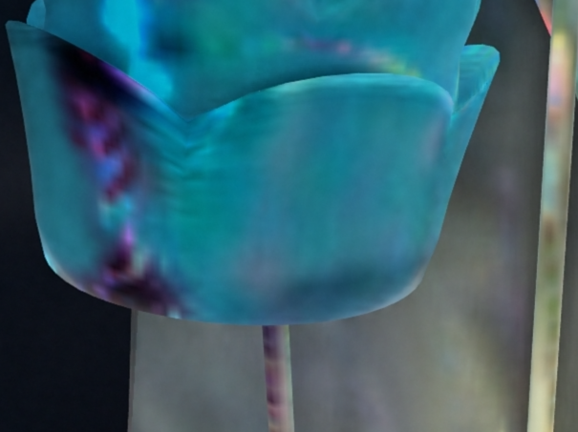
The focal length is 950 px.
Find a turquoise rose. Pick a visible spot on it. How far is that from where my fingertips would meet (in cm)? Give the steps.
Where the fingertips would meet: at (283, 220), depth ≈ 11.1 cm
Turquoise rose: at (169, 137), depth ≈ 9.8 cm
Ahead = object depth − fingertip depth = 9.8 − 11.1 = -1.3 cm
Right of the fingertips ≈ -1.0 cm
Down from the fingertips ≈ -0.9 cm
Total distance = √(ahead² + right² + down²) = √((-1.3)² + (-1.0)² + (-0.9)²) = 1.9 cm
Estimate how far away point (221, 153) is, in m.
0.10
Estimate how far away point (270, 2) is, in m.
0.10
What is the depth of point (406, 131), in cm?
10.4
